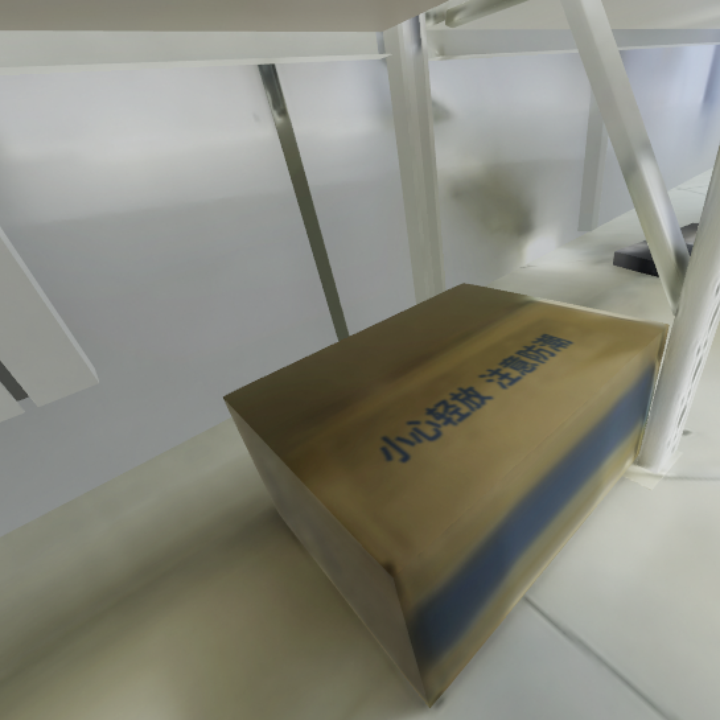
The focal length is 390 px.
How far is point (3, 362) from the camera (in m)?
0.387
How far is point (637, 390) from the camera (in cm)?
37.5
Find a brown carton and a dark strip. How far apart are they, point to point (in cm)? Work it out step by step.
Brown carton: at (453, 445), depth ≈ 27.6 cm
Dark strip: at (289, 149), depth ≈ 56.7 cm
Difference in the image plane ≈ 43.4 cm
Depth difference = 56.7 − 27.6 = 29.1 cm
Straight-line distance = √(difference in the image plane² + depth difference²) = √(43.4² + 29.1²) = 52.3 cm
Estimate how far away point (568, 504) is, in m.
0.349
